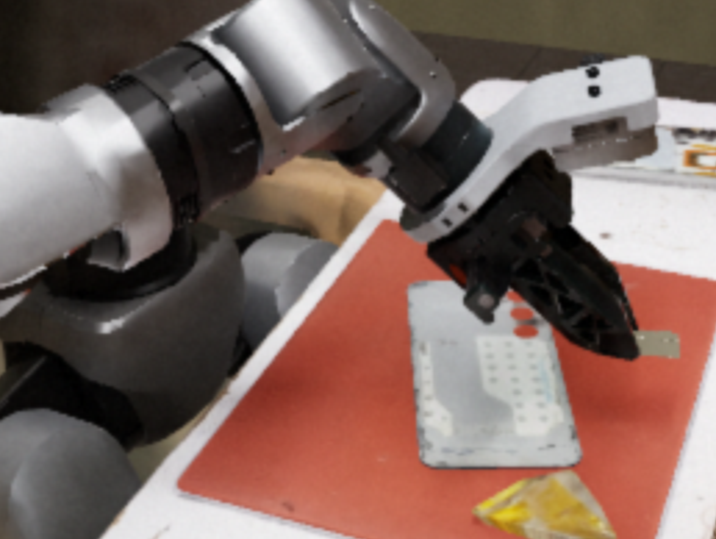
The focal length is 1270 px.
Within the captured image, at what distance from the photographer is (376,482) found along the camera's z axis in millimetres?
567

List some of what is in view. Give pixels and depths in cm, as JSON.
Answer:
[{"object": "grey phone back cover", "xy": [481, 393], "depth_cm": 62.1}, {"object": "red mat", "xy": [270, 459], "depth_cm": 58.1}, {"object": "yellow packet", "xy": [517, 512], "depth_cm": 54.0}]

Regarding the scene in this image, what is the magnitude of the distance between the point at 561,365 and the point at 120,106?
29.6 centimetres

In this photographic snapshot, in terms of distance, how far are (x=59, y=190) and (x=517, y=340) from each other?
1.023ft

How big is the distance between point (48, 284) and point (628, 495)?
1.130ft

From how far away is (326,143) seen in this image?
523mm

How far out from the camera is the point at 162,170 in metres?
0.43

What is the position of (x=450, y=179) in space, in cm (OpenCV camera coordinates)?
(3.8, -3.7, 52.8)

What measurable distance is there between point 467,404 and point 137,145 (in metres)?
0.25

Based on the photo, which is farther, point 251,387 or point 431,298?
point 431,298

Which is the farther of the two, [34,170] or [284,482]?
[284,482]

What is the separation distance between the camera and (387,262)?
0.73m

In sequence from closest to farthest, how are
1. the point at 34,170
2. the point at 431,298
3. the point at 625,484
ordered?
the point at 34,170
the point at 625,484
the point at 431,298

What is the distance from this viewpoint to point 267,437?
0.59 metres

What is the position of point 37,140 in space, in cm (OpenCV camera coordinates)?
(-10.5, -4.2, 41.3)

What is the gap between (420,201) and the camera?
1.709 ft

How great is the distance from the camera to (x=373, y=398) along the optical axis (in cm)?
62.0

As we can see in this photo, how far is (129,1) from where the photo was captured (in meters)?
0.56
